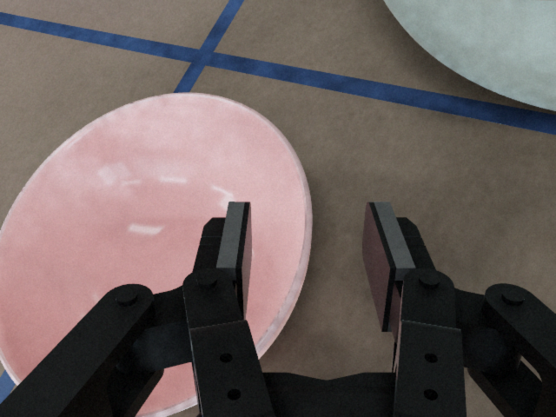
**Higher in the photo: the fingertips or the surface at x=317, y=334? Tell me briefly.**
In the photo, the fingertips appear higher than the surface at x=317, y=334.

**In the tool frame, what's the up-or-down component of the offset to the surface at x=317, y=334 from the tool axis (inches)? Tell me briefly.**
2.7 inches down in the tool frame.

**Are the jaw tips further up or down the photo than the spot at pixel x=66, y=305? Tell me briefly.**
In the photo, the jaw tips appear further up.

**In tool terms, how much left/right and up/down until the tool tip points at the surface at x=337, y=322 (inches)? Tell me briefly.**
Roughly 0.6 inches to the right and 2.5 inches down.

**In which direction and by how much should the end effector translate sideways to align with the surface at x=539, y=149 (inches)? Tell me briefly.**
Roughly 4.1 inches to the right.

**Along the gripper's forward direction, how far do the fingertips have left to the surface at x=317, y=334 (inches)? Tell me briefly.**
Estimated 1.0 inches.

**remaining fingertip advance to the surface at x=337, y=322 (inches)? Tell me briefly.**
Approx. 1.1 inches.

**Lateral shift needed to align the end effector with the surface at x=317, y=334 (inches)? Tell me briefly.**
Should be 0.3 inches to the right.

